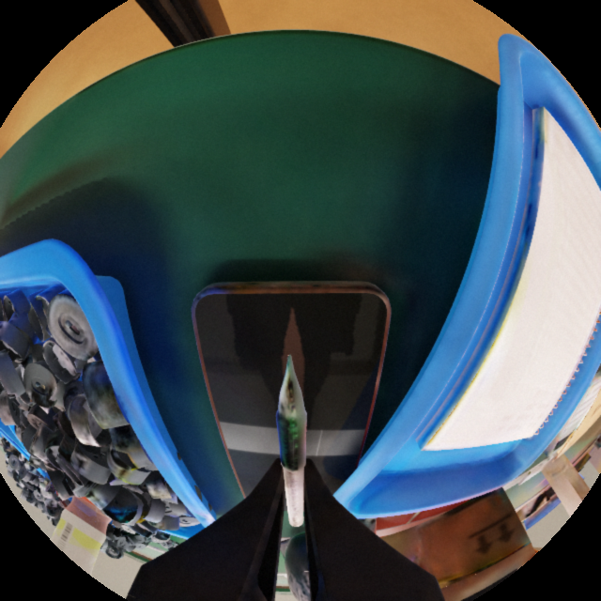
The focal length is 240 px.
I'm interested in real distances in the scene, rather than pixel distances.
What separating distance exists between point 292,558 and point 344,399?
8.31 inches

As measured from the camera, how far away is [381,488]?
11.4 cm

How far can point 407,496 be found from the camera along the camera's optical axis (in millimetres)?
111

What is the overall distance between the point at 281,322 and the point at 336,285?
0.022 meters

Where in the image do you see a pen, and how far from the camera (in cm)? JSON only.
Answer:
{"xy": [292, 443], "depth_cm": 6.7}

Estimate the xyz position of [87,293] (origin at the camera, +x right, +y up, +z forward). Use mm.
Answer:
(-65, 2, 53)

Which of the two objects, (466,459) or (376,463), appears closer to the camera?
(376,463)

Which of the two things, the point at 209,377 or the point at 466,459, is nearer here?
the point at 209,377

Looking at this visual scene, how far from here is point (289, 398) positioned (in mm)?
62

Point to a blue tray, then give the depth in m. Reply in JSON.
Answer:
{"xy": [53, 265], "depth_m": 0.049}

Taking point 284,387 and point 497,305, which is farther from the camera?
point 497,305

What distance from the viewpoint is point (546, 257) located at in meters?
0.069

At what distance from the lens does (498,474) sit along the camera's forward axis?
0.405ft

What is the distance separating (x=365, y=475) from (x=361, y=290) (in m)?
0.081

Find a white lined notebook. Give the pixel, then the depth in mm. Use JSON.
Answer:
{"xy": [496, 396], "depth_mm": 93}

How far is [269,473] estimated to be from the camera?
0.068 m

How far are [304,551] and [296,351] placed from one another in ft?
0.724

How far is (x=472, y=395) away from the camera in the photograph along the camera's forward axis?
0.091 metres

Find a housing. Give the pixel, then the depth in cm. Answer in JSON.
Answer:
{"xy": [95, 380], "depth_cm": 6.0}

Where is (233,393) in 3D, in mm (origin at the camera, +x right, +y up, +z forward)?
(-27, -37, 87)

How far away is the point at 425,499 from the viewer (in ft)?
0.358
